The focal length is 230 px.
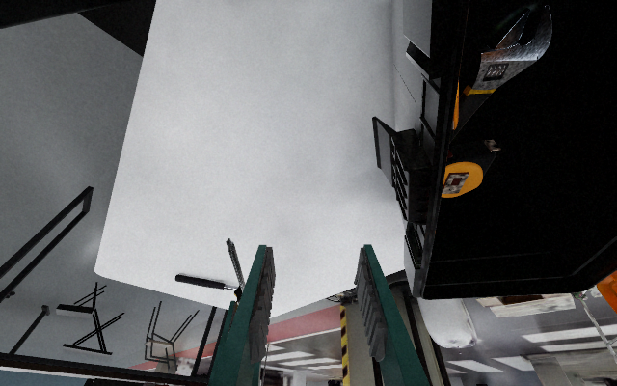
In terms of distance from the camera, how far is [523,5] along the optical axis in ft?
0.61

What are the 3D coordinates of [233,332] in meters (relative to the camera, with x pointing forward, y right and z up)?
(0.083, -0.027, -0.051)

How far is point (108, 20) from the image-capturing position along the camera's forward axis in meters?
0.53

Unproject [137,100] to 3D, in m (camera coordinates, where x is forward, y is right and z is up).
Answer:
(0.269, -0.204, 0.110)

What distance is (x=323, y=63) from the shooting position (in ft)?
0.75

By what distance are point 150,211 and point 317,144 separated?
0.35m

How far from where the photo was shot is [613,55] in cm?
17.2

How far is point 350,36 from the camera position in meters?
0.21

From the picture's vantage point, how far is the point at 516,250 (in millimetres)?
275

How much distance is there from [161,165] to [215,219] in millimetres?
138

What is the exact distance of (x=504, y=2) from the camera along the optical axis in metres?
0.19

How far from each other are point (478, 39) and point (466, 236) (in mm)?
229

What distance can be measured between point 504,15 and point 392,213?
0.28 m

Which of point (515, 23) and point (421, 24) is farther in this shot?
point (515, 23)

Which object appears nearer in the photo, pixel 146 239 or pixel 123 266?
pixel 146 239

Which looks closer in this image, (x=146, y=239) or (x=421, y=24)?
(x=421, y=24)

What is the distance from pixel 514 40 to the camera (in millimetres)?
193
